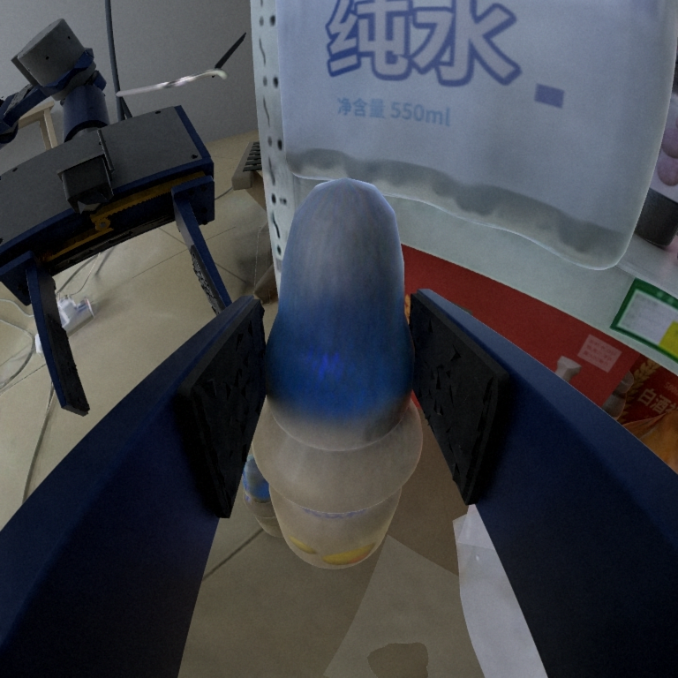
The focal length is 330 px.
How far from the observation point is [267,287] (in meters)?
0.727

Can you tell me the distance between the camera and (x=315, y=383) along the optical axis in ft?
0.227

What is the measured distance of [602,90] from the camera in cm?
8.1

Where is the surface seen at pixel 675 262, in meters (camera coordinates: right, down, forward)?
(0.273, -0.062, 0.166)

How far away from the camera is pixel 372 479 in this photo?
3.32 inches

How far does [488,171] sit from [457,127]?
0.028 metres

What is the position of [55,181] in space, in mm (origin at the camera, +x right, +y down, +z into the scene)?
(-178, -99, 139)

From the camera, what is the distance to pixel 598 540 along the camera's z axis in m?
0.020

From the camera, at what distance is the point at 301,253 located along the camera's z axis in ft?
0.198

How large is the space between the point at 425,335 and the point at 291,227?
0.123 feet

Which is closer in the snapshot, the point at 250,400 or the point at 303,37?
the point at 250,400

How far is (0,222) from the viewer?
0.390ft

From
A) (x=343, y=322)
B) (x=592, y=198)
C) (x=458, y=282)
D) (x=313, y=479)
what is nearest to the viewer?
(x=343, y=322)

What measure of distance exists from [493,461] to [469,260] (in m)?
0.205

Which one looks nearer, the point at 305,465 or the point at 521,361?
the point at 521,361

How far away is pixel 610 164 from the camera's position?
0.324 ft

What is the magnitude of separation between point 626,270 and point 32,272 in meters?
0.345
